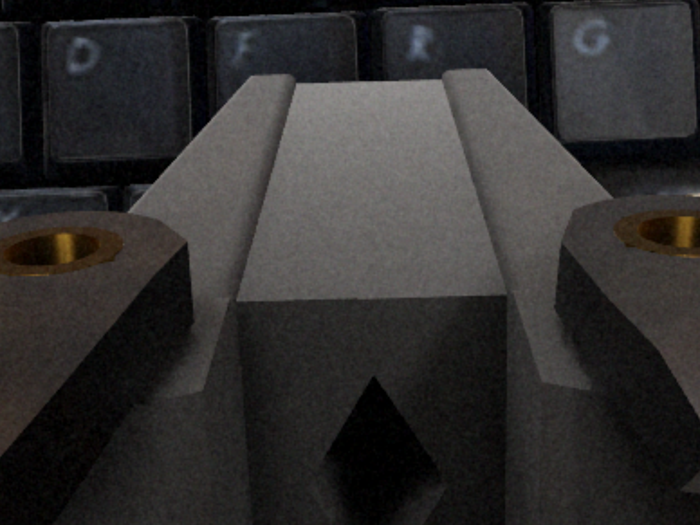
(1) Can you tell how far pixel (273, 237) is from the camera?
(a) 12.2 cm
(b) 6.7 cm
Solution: (b) 6.7 cm
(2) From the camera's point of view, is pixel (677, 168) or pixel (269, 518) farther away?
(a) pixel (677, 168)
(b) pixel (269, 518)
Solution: (a) pixel (677, 168)
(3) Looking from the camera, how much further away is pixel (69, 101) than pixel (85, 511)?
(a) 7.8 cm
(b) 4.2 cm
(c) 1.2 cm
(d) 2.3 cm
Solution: (a) 7.8 cm
